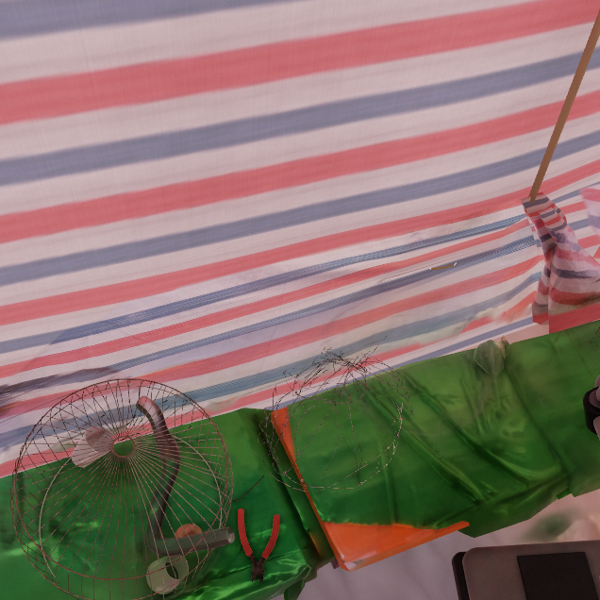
What is the distance between the camera and the red handled pliers @ column 256, row 567?
Options: 0.83 m | 1.70 m | 1.19 m
Answer: 1.70 m
Find the distance between the spot at pixel column 58, row 591 and the red handled pliers @ column 256, row 567.
Options: 0.47 m | 0.86 m
Answer: 0.47 m
Estimate, in the real 3D scene, the distance from the spot at pixel column 328, row 551 to the spot at pixel column 387, row 377.
Options: 0.50 m | 0.25 m
Answer: 0.50 m
The spot at pixel column 37, row 509 is how far from the spot at pixel column 427, row 381?
Options: 1.10 m | 0.57 m | 0.30 m
Answer: 1.10 m
